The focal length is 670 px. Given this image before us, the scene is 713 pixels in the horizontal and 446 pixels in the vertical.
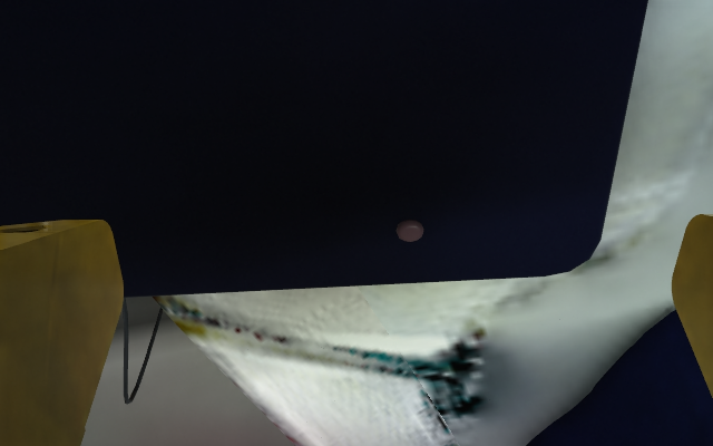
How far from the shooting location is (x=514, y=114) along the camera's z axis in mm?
139

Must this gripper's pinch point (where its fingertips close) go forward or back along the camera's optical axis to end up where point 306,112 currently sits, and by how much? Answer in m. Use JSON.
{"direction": "forward", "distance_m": 0.041}

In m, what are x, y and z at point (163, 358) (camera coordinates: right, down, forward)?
(-0.348, 0.244, 1.201)

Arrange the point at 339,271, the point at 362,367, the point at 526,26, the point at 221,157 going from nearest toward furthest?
the point at 526,26, the point at 221,157, the point at 339,271, the point at 362,367

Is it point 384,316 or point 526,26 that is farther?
point 384,316

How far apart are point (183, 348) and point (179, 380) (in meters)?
0.069

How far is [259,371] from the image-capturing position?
0.219 metres

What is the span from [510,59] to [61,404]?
0.098 m

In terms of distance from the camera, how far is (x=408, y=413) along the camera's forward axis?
241 mm

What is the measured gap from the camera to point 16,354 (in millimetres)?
72

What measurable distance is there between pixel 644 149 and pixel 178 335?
1166mm

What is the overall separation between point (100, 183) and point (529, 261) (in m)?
0.107

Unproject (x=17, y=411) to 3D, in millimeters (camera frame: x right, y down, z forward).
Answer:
(-37, 21, 73)

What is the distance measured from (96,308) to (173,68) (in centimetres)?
6.0

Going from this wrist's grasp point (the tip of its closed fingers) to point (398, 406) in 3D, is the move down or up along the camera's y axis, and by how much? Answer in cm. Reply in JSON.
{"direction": "down", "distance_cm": 6.0}

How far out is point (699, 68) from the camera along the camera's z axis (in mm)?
139

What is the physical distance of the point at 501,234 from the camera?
0.539 feet

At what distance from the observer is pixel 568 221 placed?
16.0 cm

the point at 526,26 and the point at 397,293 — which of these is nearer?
the point at 526,26

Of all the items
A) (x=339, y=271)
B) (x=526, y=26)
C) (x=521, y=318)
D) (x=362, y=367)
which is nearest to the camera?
(x=526, y=26)

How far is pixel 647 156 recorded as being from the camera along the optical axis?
0.155m

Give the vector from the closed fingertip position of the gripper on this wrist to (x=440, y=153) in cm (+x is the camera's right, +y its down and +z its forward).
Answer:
(1.2, -2.1, 4.7)

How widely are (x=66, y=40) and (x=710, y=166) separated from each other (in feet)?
0.474

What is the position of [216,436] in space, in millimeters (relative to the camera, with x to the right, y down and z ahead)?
(-219, 334, 1043)

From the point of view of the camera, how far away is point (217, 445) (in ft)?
3.382

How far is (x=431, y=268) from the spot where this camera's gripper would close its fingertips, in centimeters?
7.5

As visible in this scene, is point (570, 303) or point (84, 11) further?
point (570, 303)
